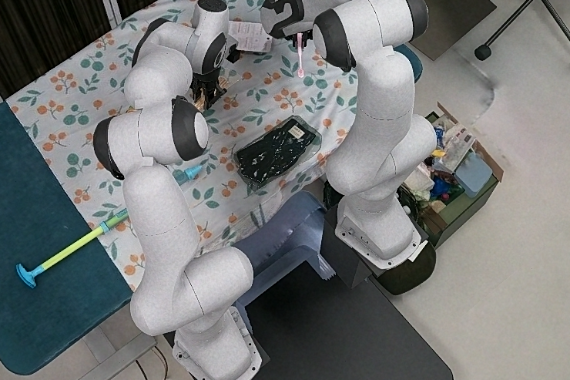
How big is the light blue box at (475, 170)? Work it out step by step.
Physical size ≈ 11.4 cm
Opposite edges: (462, 187), (483, 161)
Size in pixels = sqrt((483 - 462)^2 + (187 - 161)^2) = 33 px
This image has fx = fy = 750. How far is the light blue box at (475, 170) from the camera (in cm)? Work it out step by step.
Depth = focal length * physical size / size in pixels = 750 * 11.4 / 33 = 259.1 cm
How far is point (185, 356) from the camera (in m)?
1.726
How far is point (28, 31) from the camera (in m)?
2.498
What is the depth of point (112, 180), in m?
2.003
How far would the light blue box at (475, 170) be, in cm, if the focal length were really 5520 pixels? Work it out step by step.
Depth = focal length * physical size / size in pixels = 5520 * 11.4 / 33 = 1906.9 cm
